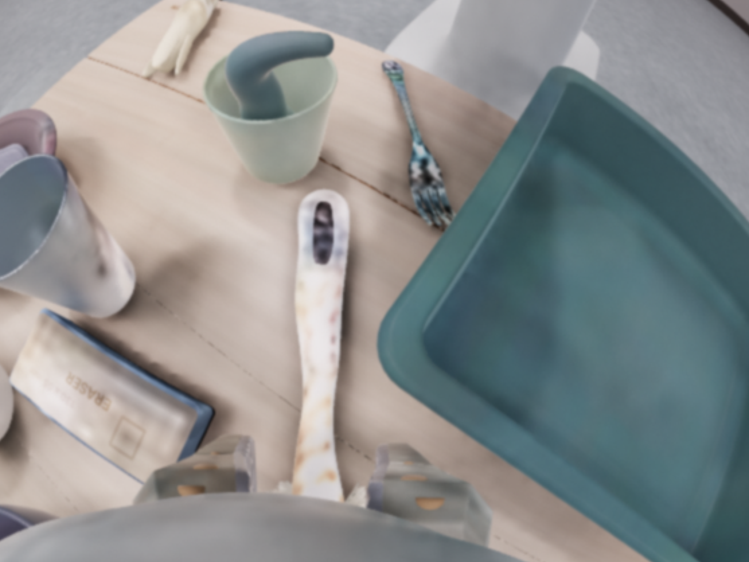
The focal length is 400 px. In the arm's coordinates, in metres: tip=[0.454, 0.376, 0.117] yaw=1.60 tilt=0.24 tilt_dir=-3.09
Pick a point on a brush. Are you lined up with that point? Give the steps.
Brush: pixel (328, 206)
Spot straight below the gripper: (317, 465)
Error right in the picture ≈ 0.006 m
Error up in the picture ≈ 0.154 m
Picture right, in the arm's axes = (cos(yaw), sin(yaw)) = (cos(1.60), sin(1.60)) = (-0.029, 1.000)
Picture up, in the arm's axes = (-sin(yaw), cos(yaw)) = (-1.000, -0.029)
Move = error right × picture right + error up × picture up = 0.006 × (-0.029, 1.000) + 0.154 × (-1.000, -0.029) = (-0.154, 0.002) m
Goal = tip + move = (0.454, 0.376) + (-0.154, 0.002) = (0.300, 0.378) m
Distance to move = √((-0.154)² + 0.002²) = 0.154 m
Lined up (within 0.02 m)? 0.154 ≥ 0.02, so no
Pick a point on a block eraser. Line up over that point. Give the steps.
Block eraser: pixel (100, 402)
Spot straight below the gripper: (317, 465)
Error right in the picture ≈ -0.121 m
Error up in the picture ≈ 0.027 m
Picture right, in the arm's axes = (cos(yaw), sin(yaw)) = (cos(1.60), sin(1.60)) = (-0.029, 1.000)
Picture up, in the arm's axes = (-sin(yaw), cos(yaw)) = (-1.000, -0.029)
Move = error right × picture right + error up × picture up = -0.121 × (-0.029, 1.000) + 0.027 × (-1.000, -0.029) = (-0.023, -0.122) m
Goal = tip + move = (0.454, 0.376) + (-0.023, -0.122) = (0.431, 0.254) m
Distance to move = √((-0.023)² + (-0.122)²) = 0.124 m
Lined up already (within 0.02 m)? 0.124 ≥ 0.02, so no
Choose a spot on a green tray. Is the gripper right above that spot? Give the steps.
Green tray: pixel (522, 344)
Spot straight below the gripper: (317, 465)
Error right in the picture ≈ 0.128 m
Error up in the picture ≈ 0.066 m
Picture right, in the arm's axes = (cos(yaw), sin(yaw)) = (cos(1.60), sin(1.60)) = (-0.029, 1.000)
Picture up, in the arm's axes = (-sin(yaw), cos(yaw)) = (-1.000, -0.029)
Move = error right × picture right + error up × picture up = 0.128 × (-0.029, 1.000) + 0.066 × (-1.000, -0.029) = (-0.070, 0.126) m
Goal = tip + move = (0.454, 0.376) + (-0.070, 0.126) = (0.384, 0.502) m
Distance to move = √((-0.070)² + 0.126²) = 0.144 m
Lined up (within 0.02 m)? 0.144 ≥ 0.02, so no
